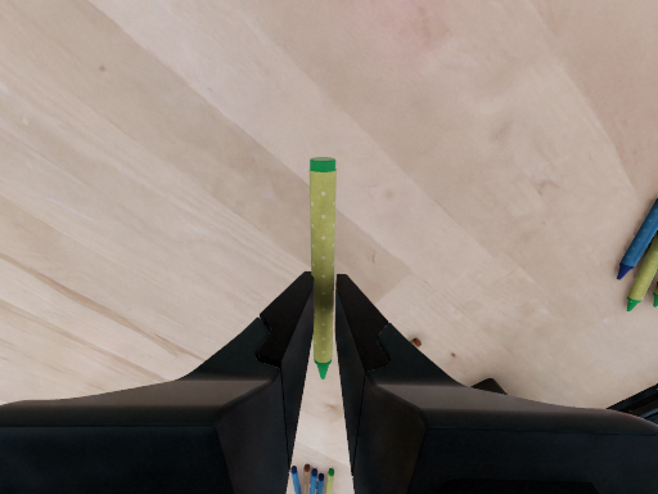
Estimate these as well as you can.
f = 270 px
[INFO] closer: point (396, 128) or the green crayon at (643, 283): point (396, 128)
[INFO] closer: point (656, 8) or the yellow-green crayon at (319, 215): the yellow-green crayon at (319, 215)
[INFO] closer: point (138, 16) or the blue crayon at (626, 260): point (138, 16)
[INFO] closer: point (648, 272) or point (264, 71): point (264, 71)
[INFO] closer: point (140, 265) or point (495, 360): point (140, 265)
